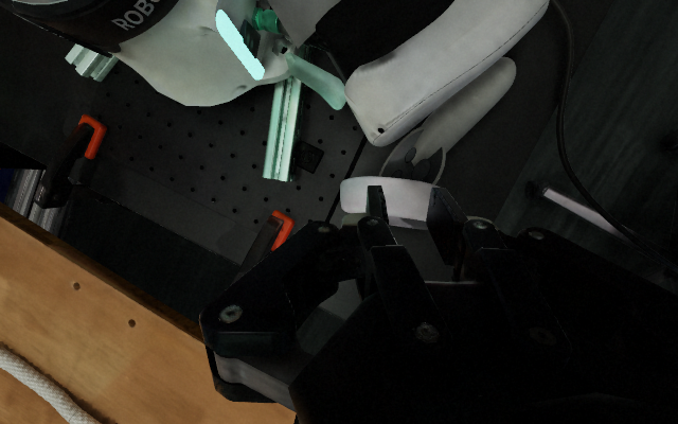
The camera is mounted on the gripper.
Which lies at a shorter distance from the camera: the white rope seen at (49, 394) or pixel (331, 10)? Pixel (331, 10) sits closer.
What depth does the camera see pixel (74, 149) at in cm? Roughly 34.0 cm.
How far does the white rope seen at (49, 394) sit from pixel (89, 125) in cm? approx 31.9 cm
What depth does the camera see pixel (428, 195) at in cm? That's 24.9 cm.
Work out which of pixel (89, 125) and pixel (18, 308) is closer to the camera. I'd say pixel (89, 125).
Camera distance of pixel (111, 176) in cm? Approximately 37.5 cm.
